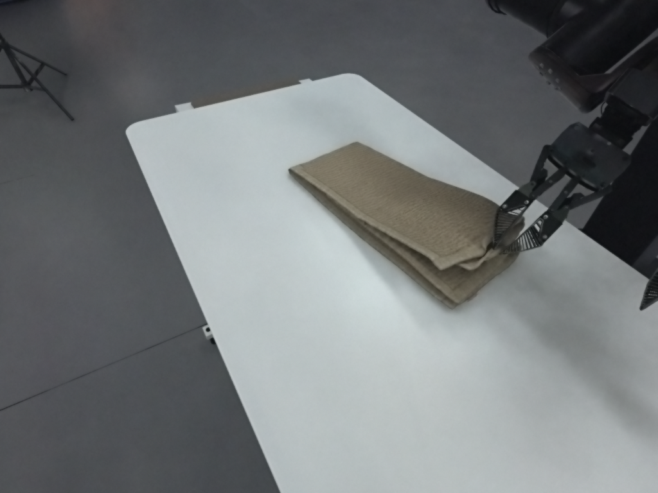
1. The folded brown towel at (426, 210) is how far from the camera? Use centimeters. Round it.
63 cm
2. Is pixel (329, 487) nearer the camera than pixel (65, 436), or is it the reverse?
Pixel (329, 487)
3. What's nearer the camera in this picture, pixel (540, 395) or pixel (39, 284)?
Pixel (540, 395)
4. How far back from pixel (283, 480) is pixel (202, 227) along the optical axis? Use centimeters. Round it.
25 cm
